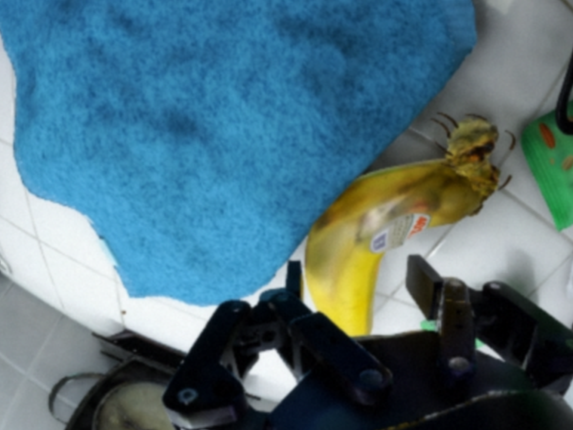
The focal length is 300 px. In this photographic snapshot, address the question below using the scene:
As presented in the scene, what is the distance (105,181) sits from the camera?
13.7 cm

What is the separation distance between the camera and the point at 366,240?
0.15 m

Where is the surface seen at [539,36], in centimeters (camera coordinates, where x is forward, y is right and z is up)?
(9.3, 11.9, 9.2)

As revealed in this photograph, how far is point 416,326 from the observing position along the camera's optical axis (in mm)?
225

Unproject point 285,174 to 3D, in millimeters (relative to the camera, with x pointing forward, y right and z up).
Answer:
(138, -1, 19)

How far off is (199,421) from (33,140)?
16.9cm

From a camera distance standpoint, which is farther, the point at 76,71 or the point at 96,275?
the point at 96,275

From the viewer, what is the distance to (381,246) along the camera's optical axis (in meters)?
0.15

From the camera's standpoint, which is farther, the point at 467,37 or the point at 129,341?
the point at 129,341

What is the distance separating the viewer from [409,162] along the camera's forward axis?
0.15 m

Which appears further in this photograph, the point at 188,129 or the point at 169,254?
the point at 169,254

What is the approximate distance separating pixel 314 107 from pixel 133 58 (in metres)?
0.09

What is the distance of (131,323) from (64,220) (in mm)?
146

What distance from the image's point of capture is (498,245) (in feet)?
0.54

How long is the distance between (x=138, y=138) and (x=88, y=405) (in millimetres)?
293

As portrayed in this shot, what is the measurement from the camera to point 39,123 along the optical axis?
12.1 cm

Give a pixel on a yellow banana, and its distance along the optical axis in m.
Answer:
(427,200), 0.134 m

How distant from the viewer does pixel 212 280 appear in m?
0.20
